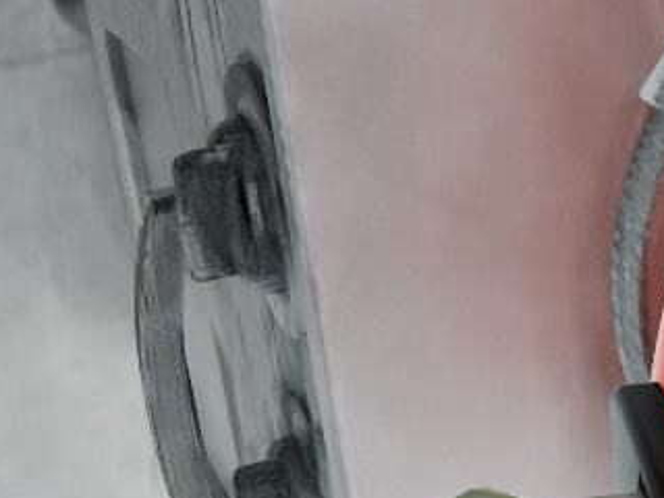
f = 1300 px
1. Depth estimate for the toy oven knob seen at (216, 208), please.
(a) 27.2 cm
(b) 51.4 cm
(a)
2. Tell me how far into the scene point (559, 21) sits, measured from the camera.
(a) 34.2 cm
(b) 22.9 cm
(b)
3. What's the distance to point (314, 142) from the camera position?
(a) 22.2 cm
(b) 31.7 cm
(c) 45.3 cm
(a)
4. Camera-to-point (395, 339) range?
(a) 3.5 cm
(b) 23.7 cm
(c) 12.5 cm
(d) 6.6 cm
(b)
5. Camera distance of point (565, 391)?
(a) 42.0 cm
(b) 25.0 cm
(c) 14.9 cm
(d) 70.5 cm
(b)
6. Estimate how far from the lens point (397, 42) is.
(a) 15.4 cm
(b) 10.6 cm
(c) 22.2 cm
(c)
